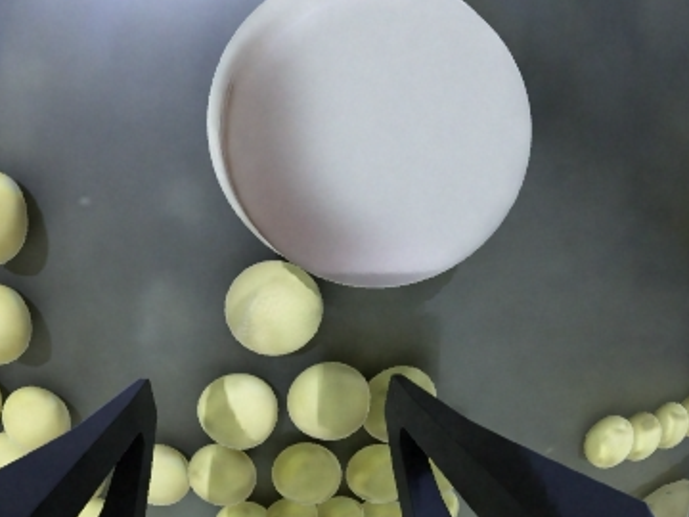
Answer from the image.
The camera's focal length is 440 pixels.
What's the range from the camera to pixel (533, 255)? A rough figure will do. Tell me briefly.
17 cm, roughly.
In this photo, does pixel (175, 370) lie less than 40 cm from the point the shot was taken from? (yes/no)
Yes.
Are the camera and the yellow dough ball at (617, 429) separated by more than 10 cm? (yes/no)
Yes.
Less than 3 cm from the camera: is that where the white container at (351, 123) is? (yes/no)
No.
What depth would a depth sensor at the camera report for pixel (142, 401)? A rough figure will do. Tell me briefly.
About 10 cm from the camera.
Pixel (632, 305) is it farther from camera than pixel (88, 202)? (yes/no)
Yes.
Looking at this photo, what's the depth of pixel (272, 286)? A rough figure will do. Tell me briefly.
Around 13 cm.
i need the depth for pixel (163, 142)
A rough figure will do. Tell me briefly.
13 cm from the camera.
